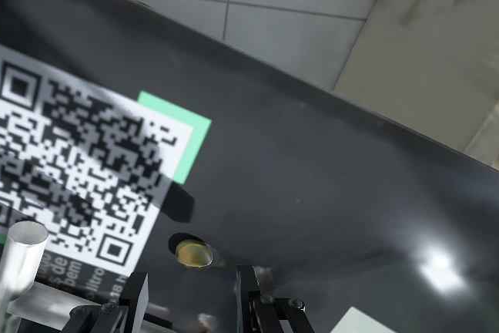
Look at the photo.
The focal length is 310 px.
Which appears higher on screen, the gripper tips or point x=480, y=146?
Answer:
Point x=480, y=146 is higher in the image.
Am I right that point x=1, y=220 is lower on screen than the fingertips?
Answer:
No.
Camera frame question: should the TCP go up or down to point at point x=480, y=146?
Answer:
In the picture, up.
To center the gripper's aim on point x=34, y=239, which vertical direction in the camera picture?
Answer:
It's up.
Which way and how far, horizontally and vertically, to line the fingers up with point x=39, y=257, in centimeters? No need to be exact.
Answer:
The move is 8 centimetres to the left and 1 centimetre up.
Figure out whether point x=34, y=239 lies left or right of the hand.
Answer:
Pretty sure it's left.
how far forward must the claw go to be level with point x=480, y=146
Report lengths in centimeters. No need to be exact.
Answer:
About 21 centimetres, forward only.
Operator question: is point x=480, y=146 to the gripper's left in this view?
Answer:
no
